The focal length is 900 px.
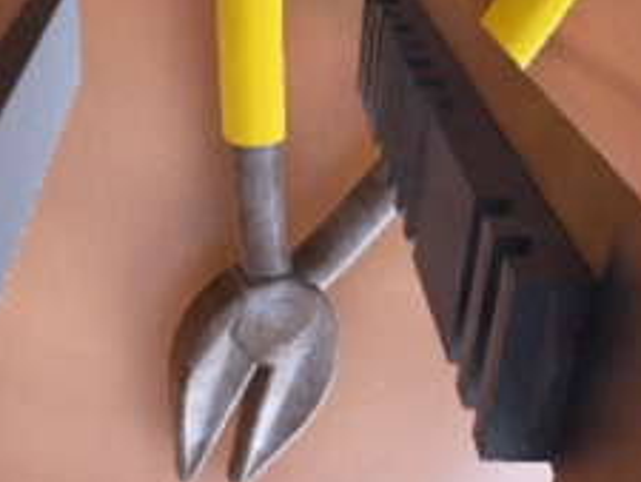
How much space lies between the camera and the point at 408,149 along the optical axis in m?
0.071

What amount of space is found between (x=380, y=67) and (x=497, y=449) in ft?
0.132

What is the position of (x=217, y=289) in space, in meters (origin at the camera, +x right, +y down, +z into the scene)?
(-0.018, 0.008, 0.159)

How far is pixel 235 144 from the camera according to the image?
145mm

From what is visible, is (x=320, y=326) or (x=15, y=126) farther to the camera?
(x=320, y=326)

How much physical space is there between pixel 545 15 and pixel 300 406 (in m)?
0.081

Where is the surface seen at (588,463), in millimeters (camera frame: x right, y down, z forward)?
(13, 11, 48)

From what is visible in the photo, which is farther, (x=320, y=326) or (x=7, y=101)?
(x=320, y=326)

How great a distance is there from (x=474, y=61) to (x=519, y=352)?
0.098ft

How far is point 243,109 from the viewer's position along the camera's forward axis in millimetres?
142

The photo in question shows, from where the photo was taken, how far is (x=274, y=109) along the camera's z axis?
14.3 cm

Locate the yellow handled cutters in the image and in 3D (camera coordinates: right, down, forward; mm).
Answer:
(280,306), at (-7, 11, 158)

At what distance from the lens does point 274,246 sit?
0.154 metres

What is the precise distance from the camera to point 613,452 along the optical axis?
4.5 centimetres

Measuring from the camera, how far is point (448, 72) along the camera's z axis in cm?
6.9

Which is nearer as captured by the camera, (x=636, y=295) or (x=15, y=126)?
(x=636, y=295)

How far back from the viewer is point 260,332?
15.8 centimetres
